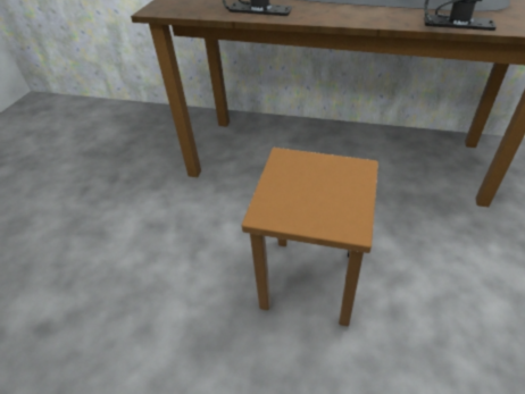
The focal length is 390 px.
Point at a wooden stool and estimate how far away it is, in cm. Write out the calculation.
Position in the image: (323, 190)
Edges: (242, 226), (371, 245)
Apparent size = √((371 − 242)² + (245 − 226)²) = 130 px
True size ≈ 31.8 cm
Depth = focal length × true size / apparent size = 390 × 31.8 / 130 = 95.4 cm
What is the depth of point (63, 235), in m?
1.496
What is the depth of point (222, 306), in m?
1.272
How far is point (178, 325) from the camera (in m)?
1.225
